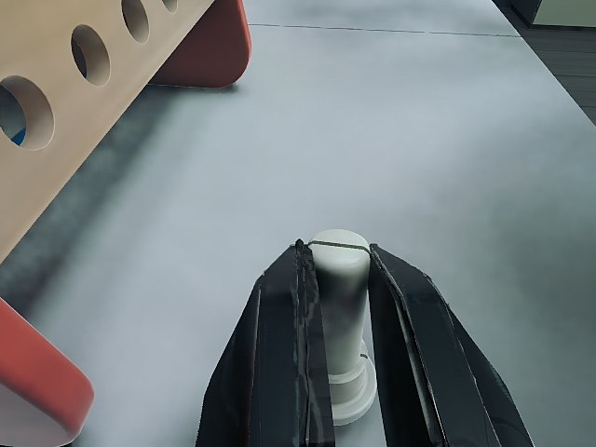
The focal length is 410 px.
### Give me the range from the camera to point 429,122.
About 26.1 centimetres.

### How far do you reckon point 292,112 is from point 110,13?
Somewhere around 14.5 centimetres.

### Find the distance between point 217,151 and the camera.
Depth: 23.4 centimetres.

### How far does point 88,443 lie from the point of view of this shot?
Roughly 12.4 centimetres.

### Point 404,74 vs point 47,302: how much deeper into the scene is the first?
My estimate is 15.1 centimetres.

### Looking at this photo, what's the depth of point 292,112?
Point 292,112 sits about 26.7 centimetres away.

